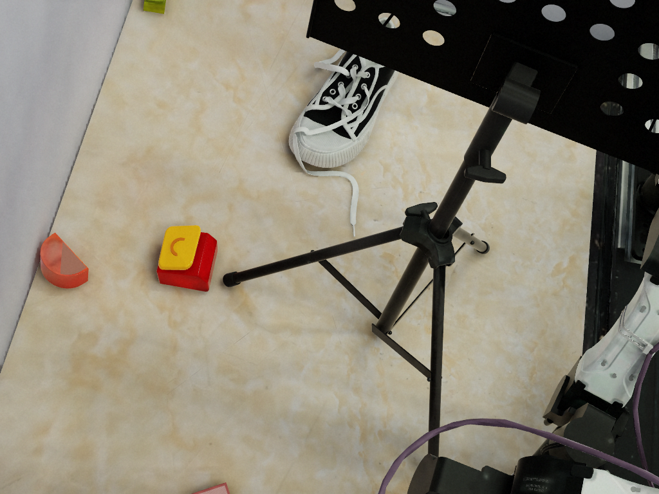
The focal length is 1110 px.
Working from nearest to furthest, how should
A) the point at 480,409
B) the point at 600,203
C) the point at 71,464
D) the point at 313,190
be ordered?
1. the point at 71,464
2. the point at 480,409
3. the point at 313,190
4. the point at 600,203

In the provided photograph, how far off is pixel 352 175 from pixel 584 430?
0.496m

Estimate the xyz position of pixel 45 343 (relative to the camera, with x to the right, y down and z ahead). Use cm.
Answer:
(-33.9, 11.5, 132.4)

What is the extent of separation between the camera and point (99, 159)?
1456 millimetres

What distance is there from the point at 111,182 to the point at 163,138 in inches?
3.89

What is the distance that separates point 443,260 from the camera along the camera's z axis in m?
1.167

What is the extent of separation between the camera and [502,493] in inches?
40.16

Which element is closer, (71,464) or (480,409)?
(71,464)

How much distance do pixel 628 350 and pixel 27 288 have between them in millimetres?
715

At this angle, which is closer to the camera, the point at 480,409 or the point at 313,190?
the point at 480,409

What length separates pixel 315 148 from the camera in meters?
1.479

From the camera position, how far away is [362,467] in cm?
132.8

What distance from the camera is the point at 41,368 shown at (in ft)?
4.294

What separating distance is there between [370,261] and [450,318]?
129 mm

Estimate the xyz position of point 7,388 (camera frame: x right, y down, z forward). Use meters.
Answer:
(-0.374, 0.165, 1.290)

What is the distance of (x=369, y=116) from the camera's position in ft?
4.992

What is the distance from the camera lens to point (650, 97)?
0.963 meters
